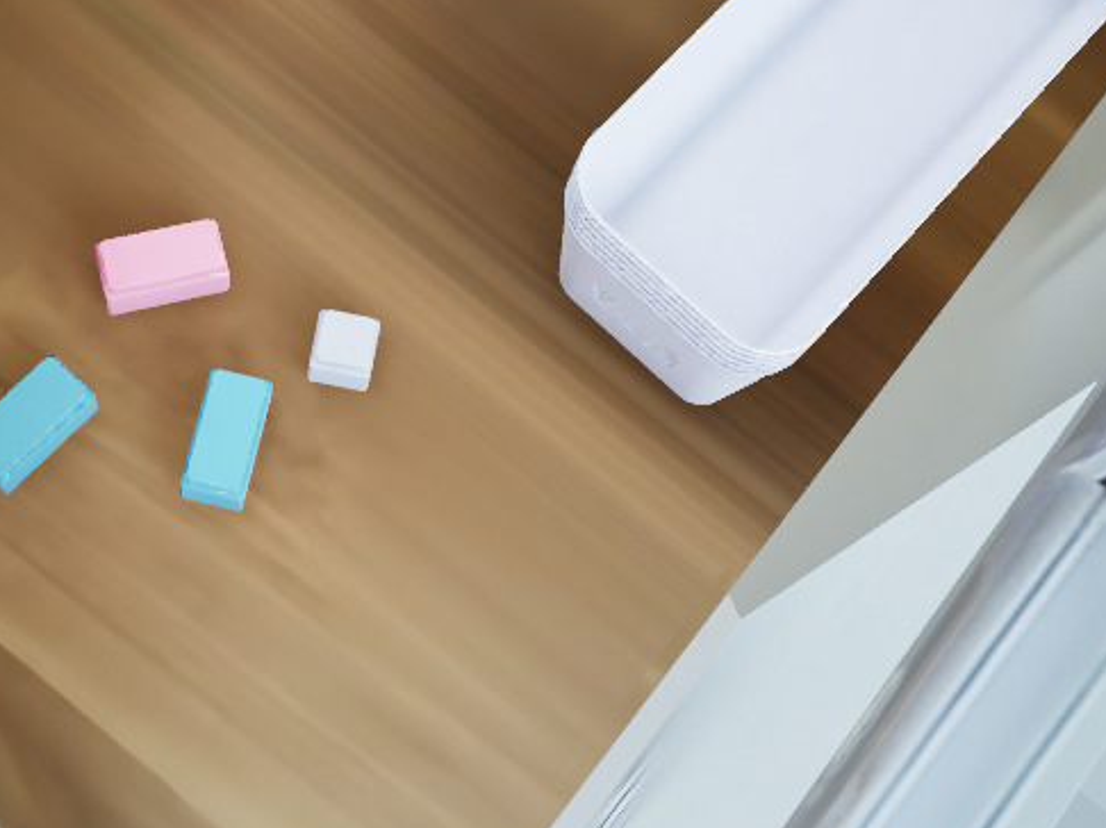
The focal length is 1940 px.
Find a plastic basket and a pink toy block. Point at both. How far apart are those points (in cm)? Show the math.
Plastic basket: at (838, 35), depth ~ 68.2 cm
Pink toy block: at (196, 249), depth ~ 62.6 cm
Offset across the image ~ 23.0 cm
Depth offset = 68.2 - 62.6 = 5.6 cm
Total distance = sqrt(offset across the image**2 + depth offset**2) = sqrt(23.0**2 + 5.6**2) = 23.7 cm
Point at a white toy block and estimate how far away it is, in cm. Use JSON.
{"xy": [333, 337], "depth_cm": 62.3}
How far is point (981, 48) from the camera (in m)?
0.69
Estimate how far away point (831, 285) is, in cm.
62.0
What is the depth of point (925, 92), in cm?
68.0
